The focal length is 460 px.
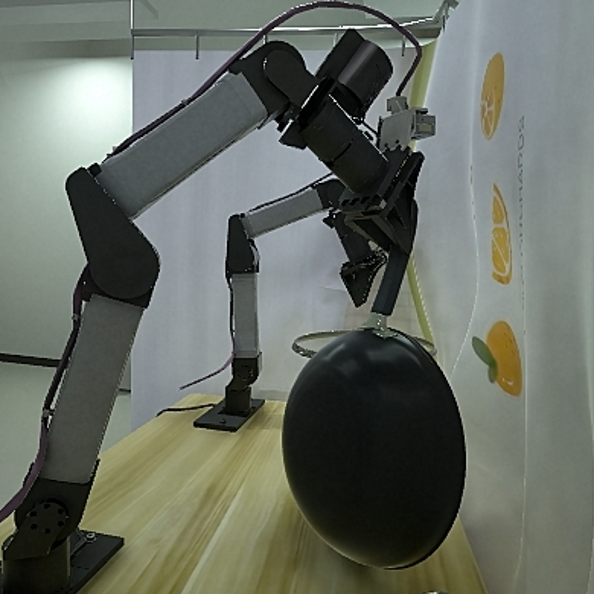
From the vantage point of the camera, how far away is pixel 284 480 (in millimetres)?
793

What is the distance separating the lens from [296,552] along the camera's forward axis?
1.960 ft

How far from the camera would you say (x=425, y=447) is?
1.544 ft

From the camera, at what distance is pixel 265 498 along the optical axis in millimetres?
730

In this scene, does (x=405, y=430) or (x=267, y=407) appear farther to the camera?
(x=267, y=407)

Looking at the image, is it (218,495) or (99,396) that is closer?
(99,396)

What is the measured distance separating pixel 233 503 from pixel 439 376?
0.405m

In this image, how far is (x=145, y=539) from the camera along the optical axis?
613mm

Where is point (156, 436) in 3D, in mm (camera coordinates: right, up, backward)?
(-296, -295, -964)

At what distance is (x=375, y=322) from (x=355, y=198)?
0.157 metres

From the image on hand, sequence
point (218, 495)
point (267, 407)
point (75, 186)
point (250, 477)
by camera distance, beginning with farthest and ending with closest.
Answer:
point (267, 407), point (250, 477), point (218, 495), point (75, 186)

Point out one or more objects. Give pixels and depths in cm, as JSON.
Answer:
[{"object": "black frying pan", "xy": [360, 495], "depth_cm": 48.9}]

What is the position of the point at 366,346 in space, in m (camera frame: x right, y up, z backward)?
(0.086, -0.062, -0.559)

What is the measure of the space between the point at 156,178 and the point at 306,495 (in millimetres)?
409

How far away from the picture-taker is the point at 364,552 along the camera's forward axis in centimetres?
50.9

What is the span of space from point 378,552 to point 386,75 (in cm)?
53.7

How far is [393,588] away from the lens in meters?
0.534

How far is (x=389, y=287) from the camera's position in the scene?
59.3 centimetres
